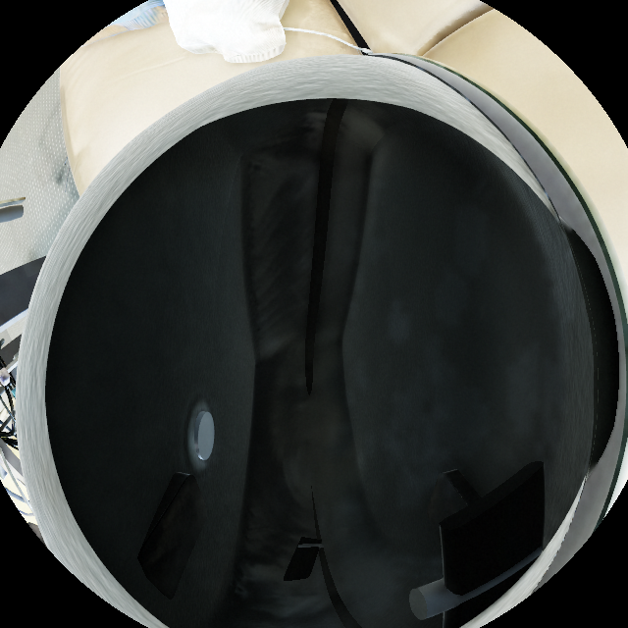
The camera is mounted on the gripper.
real distance the spot at pixel (421,125) to the spot at pixel (340,423)	24 cm
viewer distance to the spot at pixel (421,125)	8 cm
the spot at pixel (270,219) or the spot at pixel (227,514) in front	The spot at pixel (227,514)
